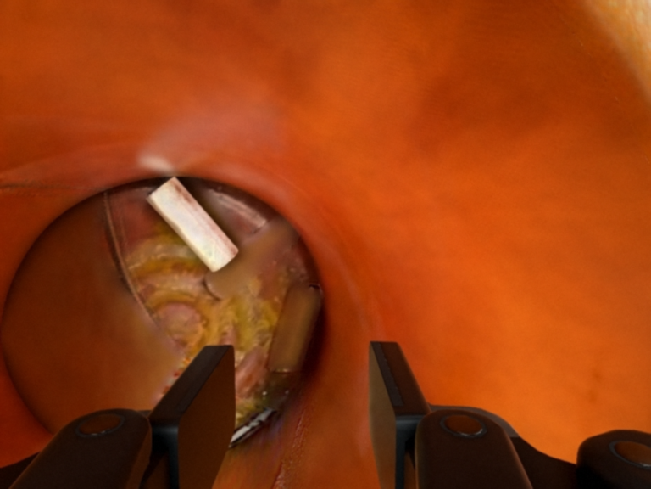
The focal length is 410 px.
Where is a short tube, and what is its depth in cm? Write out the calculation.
Position in the image: (184, 224)
Edges: (159, 186), (226, 263)
Size in the image = sqrt((226 - 159)**2 + (263 - 186)**2) = 102 px
True size ~ 6.1 cm
Depth = focal length * true size / size in the image = 410 * 6.1 / 102 = 24.5 cm
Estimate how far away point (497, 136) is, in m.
0.10
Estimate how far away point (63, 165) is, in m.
0.18
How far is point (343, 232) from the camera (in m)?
0.22
